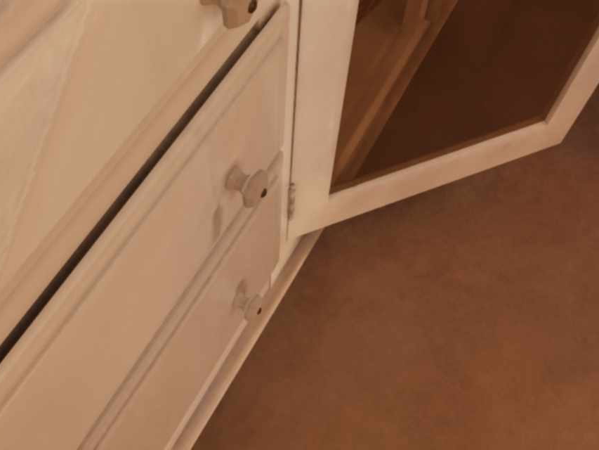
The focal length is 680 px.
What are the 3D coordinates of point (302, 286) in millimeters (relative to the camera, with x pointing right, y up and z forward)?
(4, -97, 1069)

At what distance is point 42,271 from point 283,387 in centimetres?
63.7

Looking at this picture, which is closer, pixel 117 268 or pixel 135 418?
pixel 117 268

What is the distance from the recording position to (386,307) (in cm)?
105.9

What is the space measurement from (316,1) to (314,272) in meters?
0.547

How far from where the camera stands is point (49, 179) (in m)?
0.345

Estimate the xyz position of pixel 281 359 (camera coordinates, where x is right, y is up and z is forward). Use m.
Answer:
(-0.026, -0.200, 1.010)

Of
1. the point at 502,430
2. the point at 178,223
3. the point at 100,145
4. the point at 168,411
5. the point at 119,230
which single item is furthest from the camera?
the point at 502,430

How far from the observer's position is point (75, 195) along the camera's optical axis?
37.5cm

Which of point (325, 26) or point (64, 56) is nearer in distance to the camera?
point (64, 56)

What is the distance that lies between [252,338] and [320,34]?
0.513m

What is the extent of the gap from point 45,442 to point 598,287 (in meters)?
0.908

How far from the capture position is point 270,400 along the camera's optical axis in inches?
38.59

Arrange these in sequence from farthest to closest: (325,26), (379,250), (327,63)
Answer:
(379,250)
(327,63)
(325,26)

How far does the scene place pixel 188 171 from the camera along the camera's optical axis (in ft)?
1.630

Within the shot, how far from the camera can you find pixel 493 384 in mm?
1009

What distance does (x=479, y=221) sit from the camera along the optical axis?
3.754 feet

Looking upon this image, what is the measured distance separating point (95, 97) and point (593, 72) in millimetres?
796

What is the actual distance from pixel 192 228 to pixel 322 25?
0.766ft

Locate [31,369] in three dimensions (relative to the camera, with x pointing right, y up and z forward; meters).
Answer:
(-0.162, -0.087, 0.413)

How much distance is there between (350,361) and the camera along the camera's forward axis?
101.5cm

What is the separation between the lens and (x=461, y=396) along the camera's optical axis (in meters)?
0.998

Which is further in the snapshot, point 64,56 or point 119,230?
point 119,230
